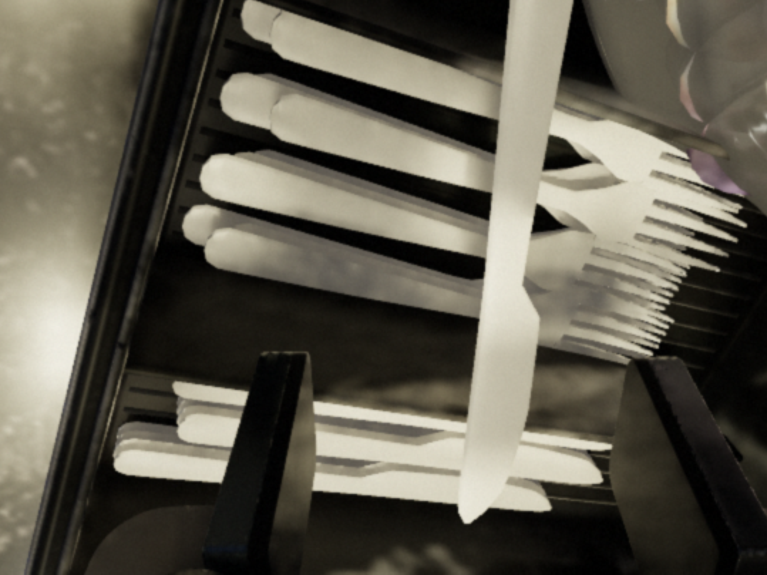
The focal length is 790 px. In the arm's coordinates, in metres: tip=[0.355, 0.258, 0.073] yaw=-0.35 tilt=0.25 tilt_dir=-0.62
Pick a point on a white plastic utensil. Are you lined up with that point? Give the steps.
White plastic utensil: pixel (337, 278)
Going straight down, the gripper lands at: (342, 138)
Offset right in the image ≈ -0.004 m
Offset up in the image ≈ -0.042 m
Image right, in the arm's axes = (cos(yaw), sin(yaw)) = (cos(-0.35), sin(-0.35)) = (0.939, -0.343)
Image up, in the arm's axes = (-sin(yaw), cos(yaw)) = (0.343, 0.939)
Move = offset right × image right + offset up × image up = -0.004 × (0.939, -0.343) + (-0.042) × (0.343, 0.939) = (-0.018, -0.038) m
Target = tip + move = (0.355, 0.258) + (-0.018, -0.038) = (0.337, 0.220) m
Length of the move = √((-0.018)² + (-0.038)²) = 0.042 m
Lined up (within 0.02 m)? 0.042 ≥ 0.02, so no
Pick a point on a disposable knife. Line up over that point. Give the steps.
Disposable knife: pixel (393, 451)
Going straight down, the gripper lands at: (342, 138)
Offset right in the image ≈ 0.012 m
Offset up in the image ≈ -0.112 m
Image right, in the arm's axes = (cos(yaw), sin(yaw)) = (cos(-0.35), sin(-0.35)) = (0.939, -0.343)
Image up, in the arm's axes = (-sin(yaw), cos(yaw)) = (0.343, 0.939)
Move = offset right × image right + offset up × image up = 0.012 × (0.939, -0.343) + (-0.112) × (0.343, 0.939) = (-0.027, -0.109) m
Target = tip + move = (0.355, 0.258) + (-0.027, -0.109) = (0.328, 0.149) m
Length of the move = √((-0.027)² + (-0.109)²) = 0.112 m
Already lined up (within 0.02 m)? 0.112 ≥ 0.02, so no
